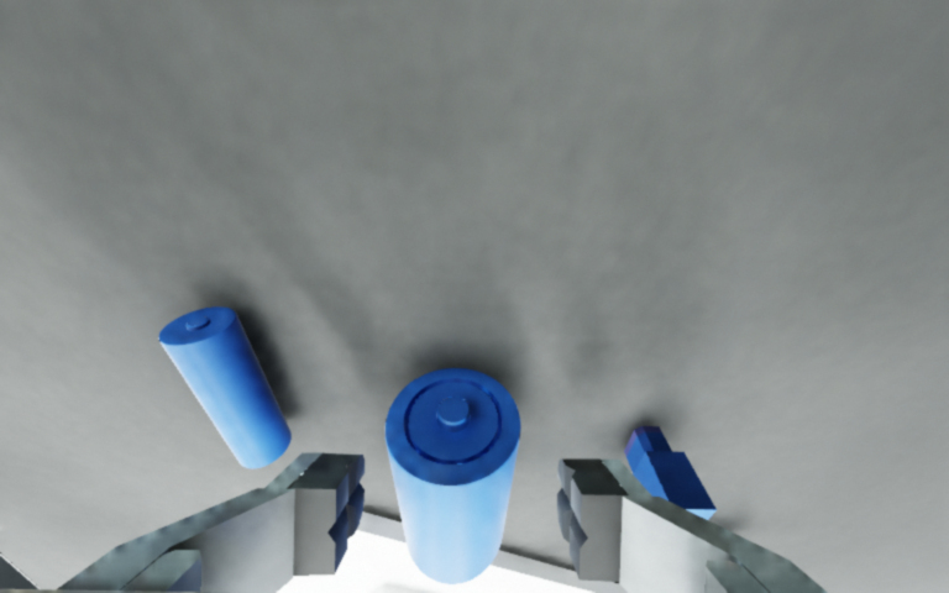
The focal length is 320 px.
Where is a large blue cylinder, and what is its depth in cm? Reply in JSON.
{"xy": [460, 481], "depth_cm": 6.7}
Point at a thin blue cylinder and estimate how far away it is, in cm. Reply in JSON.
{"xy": [258, 433], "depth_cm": 9.1}
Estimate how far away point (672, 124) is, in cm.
6.2
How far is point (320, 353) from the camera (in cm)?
9.5
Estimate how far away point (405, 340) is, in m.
0.09
